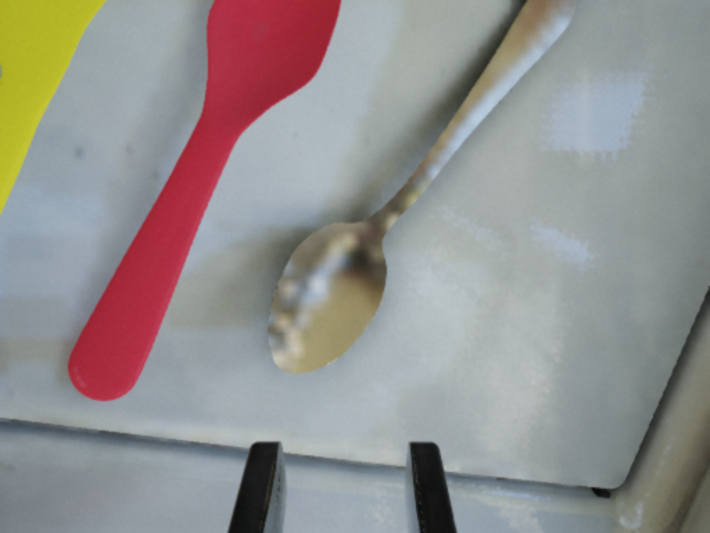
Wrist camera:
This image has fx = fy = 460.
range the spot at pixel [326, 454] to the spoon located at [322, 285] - 7.6 centimetres
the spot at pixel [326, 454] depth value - 18.7 centimetres
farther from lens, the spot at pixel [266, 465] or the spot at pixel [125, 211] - The spot at pixel [125, 211]
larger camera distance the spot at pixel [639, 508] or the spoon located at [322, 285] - The spot at pixel [639, 508]
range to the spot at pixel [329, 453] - 18.7 centimetres
